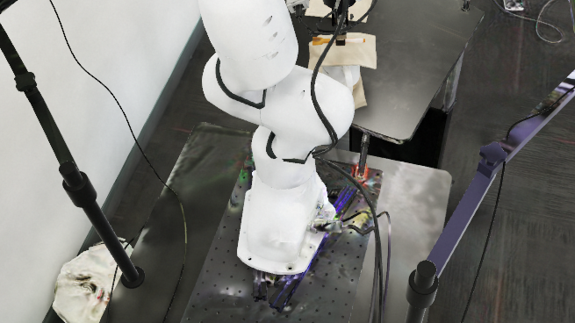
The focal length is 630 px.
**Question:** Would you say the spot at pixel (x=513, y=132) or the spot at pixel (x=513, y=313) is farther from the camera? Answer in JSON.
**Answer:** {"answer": "spot at pixel (x=513, y=313)"}

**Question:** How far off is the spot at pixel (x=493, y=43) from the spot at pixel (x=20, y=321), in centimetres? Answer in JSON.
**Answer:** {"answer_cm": 229}

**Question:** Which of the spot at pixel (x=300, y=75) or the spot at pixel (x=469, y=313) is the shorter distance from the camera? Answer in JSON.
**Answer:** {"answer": "spot at pixel (x=300, y=75)"}

